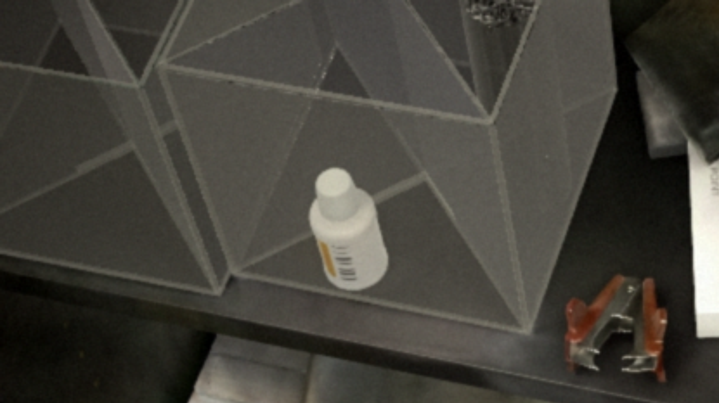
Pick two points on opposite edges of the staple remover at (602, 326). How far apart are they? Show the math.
True size ≈ 4.3 cm
Opposite edges: (568, 324), (664, 330)
Size in the image = √((664 − 568)² + (330 − 324)²) = 96 px
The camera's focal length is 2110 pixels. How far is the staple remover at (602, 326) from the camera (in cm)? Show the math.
Distance = focal length × true size ÷ size in the image = 2110 × 4.3 ÷ 96 = 94.5 cm
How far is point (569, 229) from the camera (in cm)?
100.2
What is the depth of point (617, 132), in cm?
103.1
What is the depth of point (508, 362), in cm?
96.5
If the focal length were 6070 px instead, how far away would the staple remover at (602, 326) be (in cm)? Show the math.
Distance = focal length × true size ÷ size in the image = 6070 × 4.3 ÷ 96 = 271.9 cm
